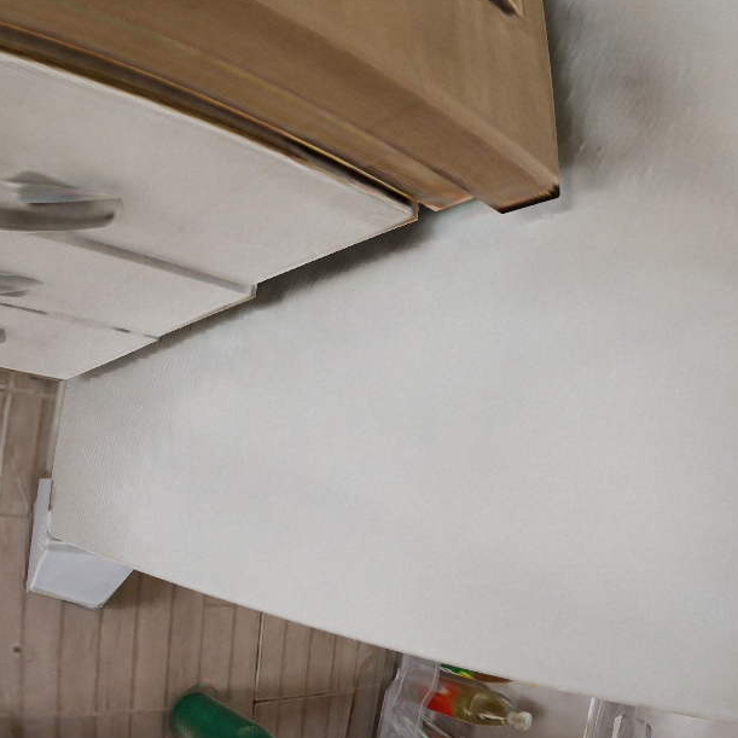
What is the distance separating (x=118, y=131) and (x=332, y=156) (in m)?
0.09

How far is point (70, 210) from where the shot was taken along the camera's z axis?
247 millimetres

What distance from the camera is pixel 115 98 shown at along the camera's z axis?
0.20 meters

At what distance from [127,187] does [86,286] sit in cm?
13.4

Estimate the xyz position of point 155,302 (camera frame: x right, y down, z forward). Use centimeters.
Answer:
(-13.9, -4.6, 40.6)

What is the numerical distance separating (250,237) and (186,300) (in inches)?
4.05

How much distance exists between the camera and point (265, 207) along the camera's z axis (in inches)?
11.19

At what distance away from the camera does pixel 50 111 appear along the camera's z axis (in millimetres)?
205

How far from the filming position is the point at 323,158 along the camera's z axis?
0.826 feet

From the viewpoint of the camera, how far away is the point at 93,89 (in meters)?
0.20

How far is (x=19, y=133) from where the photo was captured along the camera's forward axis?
0.22 metres

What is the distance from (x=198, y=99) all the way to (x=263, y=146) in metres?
0.03

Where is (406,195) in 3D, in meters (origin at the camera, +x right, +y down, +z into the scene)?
(0.017, -0.079, 0.284)

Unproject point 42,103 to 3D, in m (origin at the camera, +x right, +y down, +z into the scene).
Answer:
(-0.114, -0.100, 0.199)

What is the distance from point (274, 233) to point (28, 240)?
0.434ft

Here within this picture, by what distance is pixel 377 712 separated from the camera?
1.06 metres

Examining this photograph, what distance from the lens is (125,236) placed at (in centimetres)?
31.7

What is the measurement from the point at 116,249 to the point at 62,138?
0.11 meters
